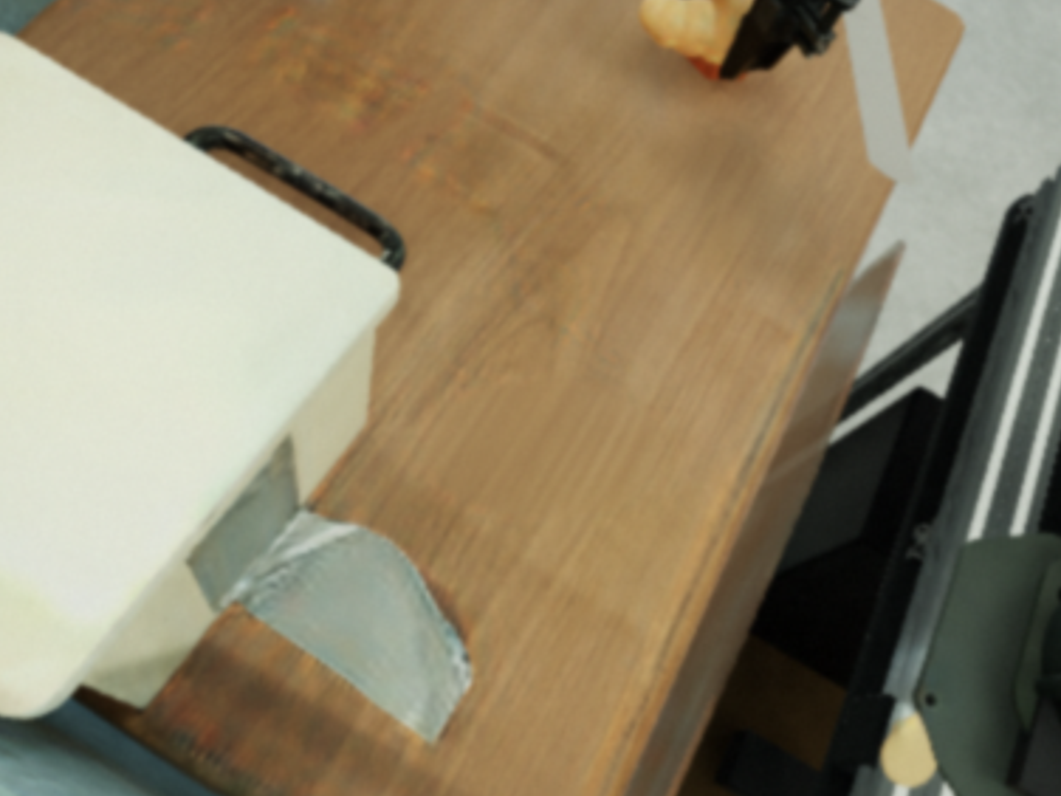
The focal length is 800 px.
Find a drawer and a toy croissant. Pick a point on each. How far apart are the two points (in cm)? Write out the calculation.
Drawer: pixel (348, 207), depth ≈ 32.9 cm
Toy croissant: pixel (701, 21), depth ≈ 35.9 cm
Difference in the image plane ≈ 17.7 cm
Depth difference = 35.9 − 32.9 = 3.0 cm
Distance = √(difference in the image plane² + depth difference²) = √(17.7² + 3.0²) = 18.0 cm
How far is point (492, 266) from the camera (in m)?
0.381
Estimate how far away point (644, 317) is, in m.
0.388
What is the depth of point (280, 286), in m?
0.239
